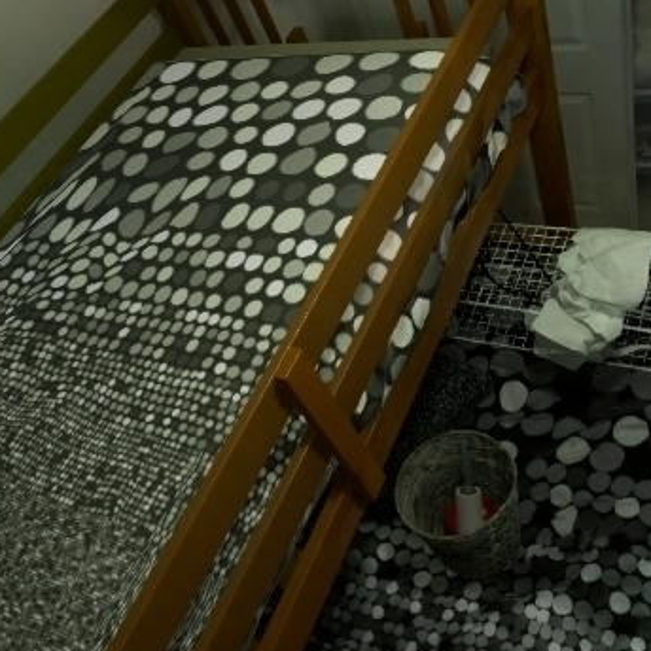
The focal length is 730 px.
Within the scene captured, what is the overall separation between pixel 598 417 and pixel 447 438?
0.425 m

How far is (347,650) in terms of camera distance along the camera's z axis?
1702 mm

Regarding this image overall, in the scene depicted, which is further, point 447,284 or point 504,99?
point 504,99

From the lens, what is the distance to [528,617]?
63.09 inches

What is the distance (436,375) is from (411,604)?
0.577 m

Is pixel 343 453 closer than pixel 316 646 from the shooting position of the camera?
Yes

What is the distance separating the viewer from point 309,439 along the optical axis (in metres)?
1.029

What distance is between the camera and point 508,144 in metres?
1.507

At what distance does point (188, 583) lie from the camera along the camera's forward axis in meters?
0.852

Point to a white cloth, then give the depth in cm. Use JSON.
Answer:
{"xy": [591, 288], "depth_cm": 158.6}

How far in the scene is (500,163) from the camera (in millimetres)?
1487

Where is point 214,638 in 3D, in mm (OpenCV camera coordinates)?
(-134, 386, 912)

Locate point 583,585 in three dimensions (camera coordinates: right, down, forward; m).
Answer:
(0.573, 0.574, 1.580)

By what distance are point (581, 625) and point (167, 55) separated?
176.7 cm

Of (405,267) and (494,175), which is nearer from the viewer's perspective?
(405,267)

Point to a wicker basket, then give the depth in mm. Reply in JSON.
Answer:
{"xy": [462, 559], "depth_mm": 1606}

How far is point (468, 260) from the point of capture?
1.419 metres

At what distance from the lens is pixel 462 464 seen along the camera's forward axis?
1.684 metres

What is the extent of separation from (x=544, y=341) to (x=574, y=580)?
53.7cm
